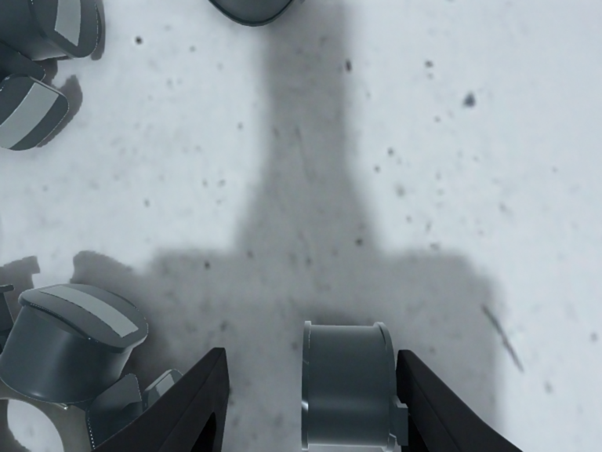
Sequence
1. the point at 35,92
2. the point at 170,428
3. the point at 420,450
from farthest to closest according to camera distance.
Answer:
the point at 35,92, the point at 420,450, the point at 170,428

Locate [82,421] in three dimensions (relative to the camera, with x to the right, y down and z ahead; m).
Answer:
(-0.054, 0.048, 0.104)

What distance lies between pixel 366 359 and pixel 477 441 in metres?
0.031

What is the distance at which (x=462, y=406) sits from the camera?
75mm

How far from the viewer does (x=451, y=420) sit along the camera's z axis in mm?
70

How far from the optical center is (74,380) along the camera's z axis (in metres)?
0.096

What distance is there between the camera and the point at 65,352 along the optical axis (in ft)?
0.305

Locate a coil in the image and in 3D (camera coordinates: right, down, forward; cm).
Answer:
(342,402), at (0.9, 3.7, 8.9)

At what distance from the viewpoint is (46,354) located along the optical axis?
9.2 cm

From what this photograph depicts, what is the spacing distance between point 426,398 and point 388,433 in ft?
0.057

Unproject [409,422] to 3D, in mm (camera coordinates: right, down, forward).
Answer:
(24, 43, 93)

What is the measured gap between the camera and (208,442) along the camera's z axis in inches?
3.62

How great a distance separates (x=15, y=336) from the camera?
0.094 metres

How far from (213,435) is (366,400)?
0.114 feet

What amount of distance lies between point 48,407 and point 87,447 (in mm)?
14

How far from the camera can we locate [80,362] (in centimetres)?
9.5

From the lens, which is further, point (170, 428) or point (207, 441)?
point (207, 441)

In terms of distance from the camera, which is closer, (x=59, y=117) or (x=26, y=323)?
(x=26, y=323)
